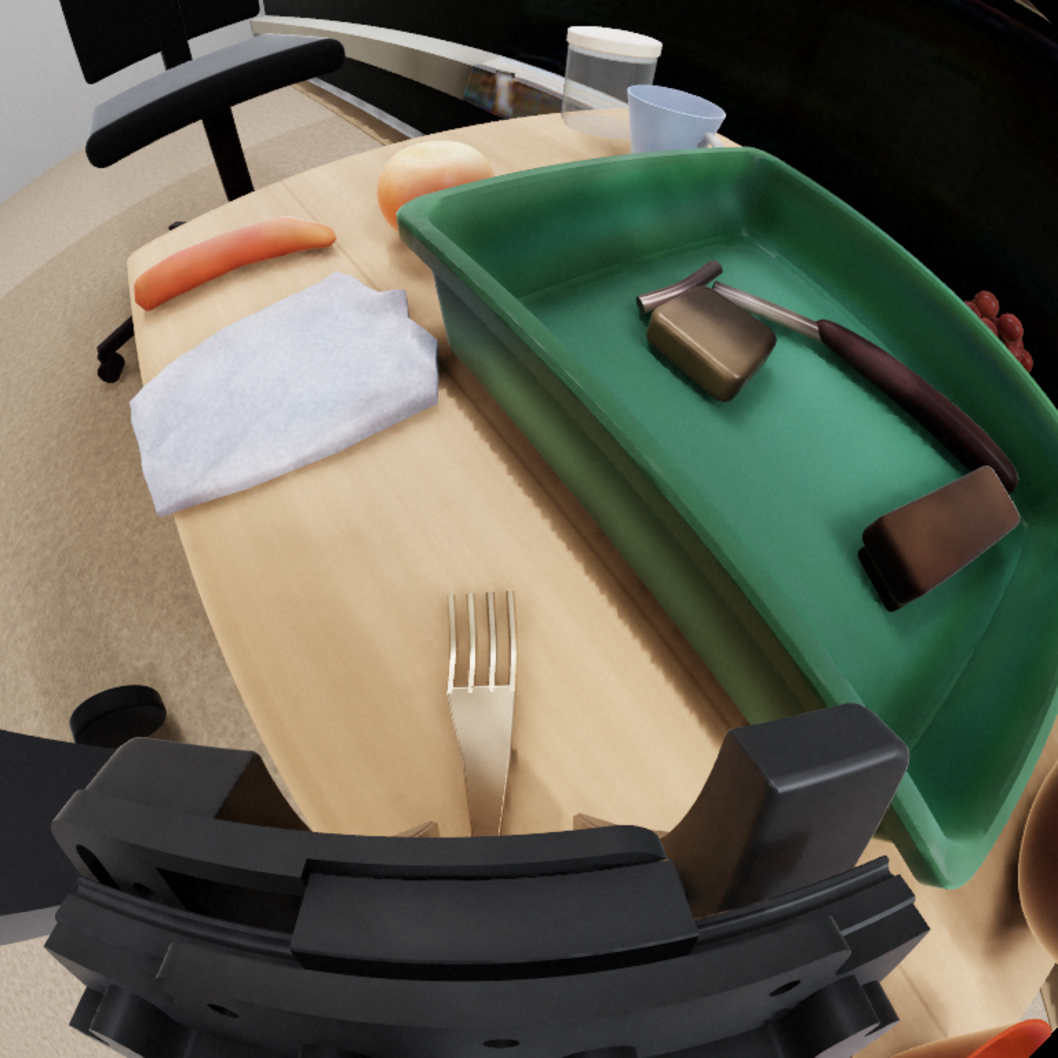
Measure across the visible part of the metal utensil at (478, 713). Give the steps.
True span ≈ 2.1 cm
Opposite edges: (450, 713), (513, 713)
Span in the image = 513 - 450 = 63 px
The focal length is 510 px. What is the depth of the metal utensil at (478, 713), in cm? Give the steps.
Depth = focal length * true span / span in the image = 510 * 2.1 / 63 = 17.0 cm
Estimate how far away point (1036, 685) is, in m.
0.116
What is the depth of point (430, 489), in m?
0.200
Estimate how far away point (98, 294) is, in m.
0.941
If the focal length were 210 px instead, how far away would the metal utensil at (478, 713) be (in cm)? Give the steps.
Depth = focal length * true span / span in the image = 210 * 2.1 / 63 = 7.0 cm
